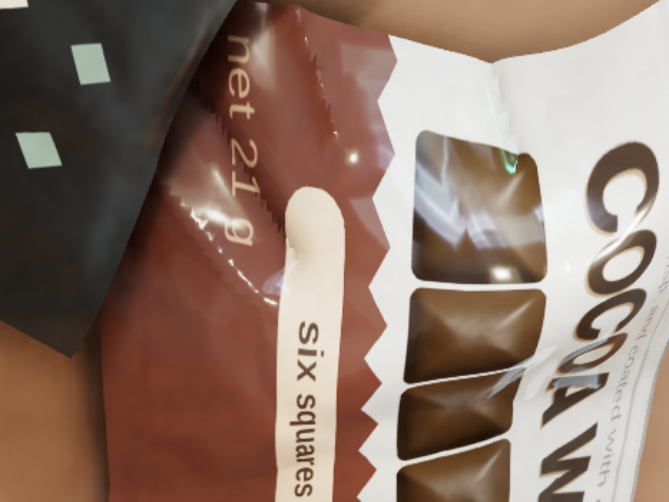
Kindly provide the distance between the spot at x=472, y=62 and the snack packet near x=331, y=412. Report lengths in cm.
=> Somewhere around 4.8 cm.
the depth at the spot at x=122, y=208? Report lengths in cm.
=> 18.1 cm, roughly.
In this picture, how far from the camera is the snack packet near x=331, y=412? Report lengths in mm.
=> The camera is 190 mm from the snack packet near x=331, y=412.
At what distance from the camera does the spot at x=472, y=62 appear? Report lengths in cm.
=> About 20.4 cm from the camera.
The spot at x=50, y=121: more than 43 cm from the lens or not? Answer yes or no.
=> no
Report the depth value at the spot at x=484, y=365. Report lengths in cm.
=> The depth is 18.6 cm.
